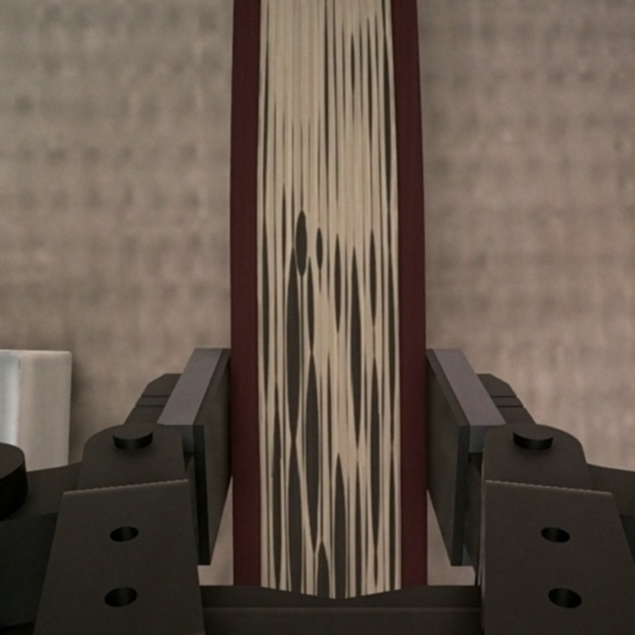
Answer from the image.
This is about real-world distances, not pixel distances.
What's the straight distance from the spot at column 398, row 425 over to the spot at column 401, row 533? 2cm
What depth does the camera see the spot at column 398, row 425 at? 13cm
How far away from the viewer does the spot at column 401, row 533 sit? 13cm
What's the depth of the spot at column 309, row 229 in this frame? 13cm
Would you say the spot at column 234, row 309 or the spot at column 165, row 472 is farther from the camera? the spot at column 234, row 309
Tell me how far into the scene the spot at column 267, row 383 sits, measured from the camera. 13cm
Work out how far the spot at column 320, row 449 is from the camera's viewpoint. 13cm
